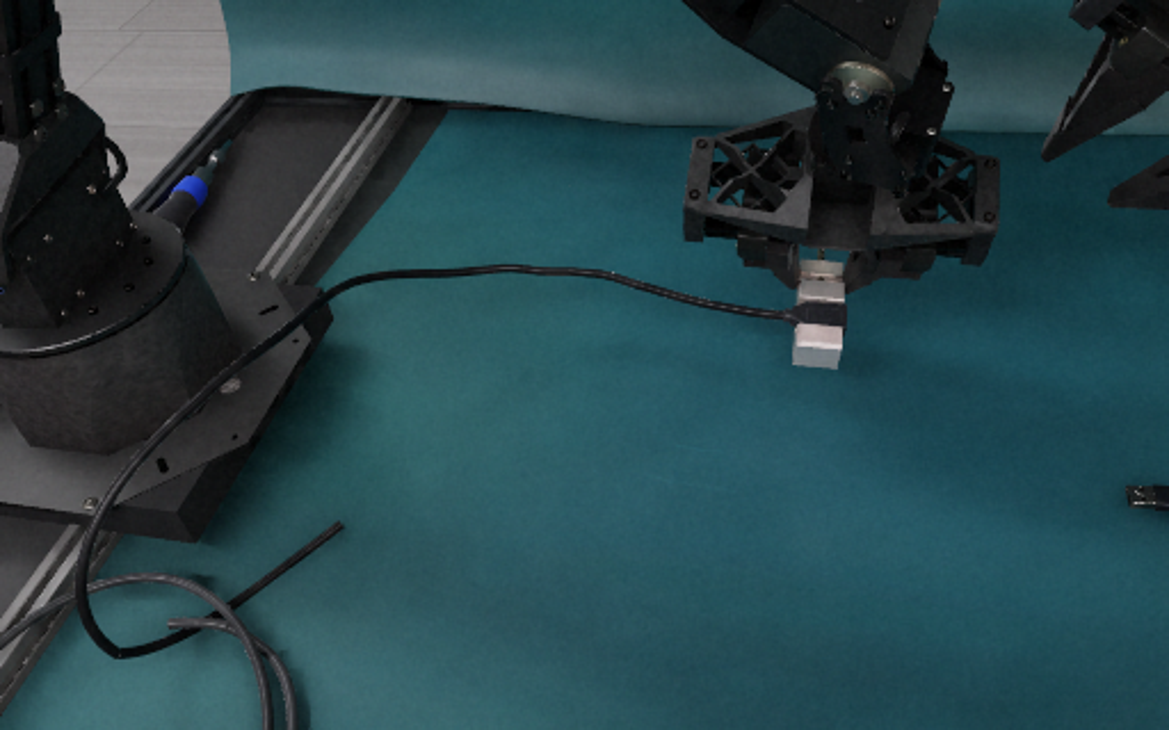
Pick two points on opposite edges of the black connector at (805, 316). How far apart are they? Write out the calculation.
Physical size ≈ 3.5 cm
Edge pixels: (783, 315), (846, 320)
Size in the image = sqrt((846 - 783)^2 + (320 - 315)^2) = 63 px
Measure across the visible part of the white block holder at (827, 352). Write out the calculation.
Physical size ≈ 2.6 cm
Edge pixels: (794, 343), (842, 348)
Size in the image = sqrt((842 - 794)^2 + (348 - 343)^2) = 48 px
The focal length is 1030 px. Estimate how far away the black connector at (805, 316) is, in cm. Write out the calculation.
Depth = focal length * physical size / size in the image = 1030 * 3.5 / 63 = 57.2 cm
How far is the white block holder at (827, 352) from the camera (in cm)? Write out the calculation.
Depth = focal length * physical size / size in the image = 1030 * 2.6 / 48 = 55.8 cm
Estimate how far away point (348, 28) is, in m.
0.882
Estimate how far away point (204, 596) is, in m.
0.527
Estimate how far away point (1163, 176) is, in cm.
47.7
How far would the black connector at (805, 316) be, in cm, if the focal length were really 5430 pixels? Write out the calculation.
Depth = focal length * physical size / size in the image = 5430 * 3.5 / 63 = 301.7 cm
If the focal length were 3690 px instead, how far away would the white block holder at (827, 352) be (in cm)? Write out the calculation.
Depth = focal length * physical size / size in the image = 3690 * 2.6 / 48 = 199.9 cm
